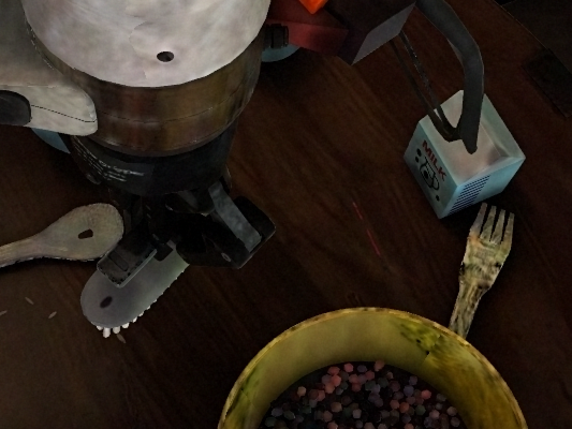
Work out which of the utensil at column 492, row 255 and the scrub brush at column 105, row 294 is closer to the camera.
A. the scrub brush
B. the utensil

A.

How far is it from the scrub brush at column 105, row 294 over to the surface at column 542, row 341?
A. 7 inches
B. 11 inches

B.

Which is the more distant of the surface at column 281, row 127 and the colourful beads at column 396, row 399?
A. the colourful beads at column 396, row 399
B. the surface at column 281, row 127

B.

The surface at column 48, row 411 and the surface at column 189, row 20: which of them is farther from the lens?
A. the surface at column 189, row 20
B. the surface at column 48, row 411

B.

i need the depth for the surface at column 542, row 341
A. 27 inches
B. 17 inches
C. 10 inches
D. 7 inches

A.

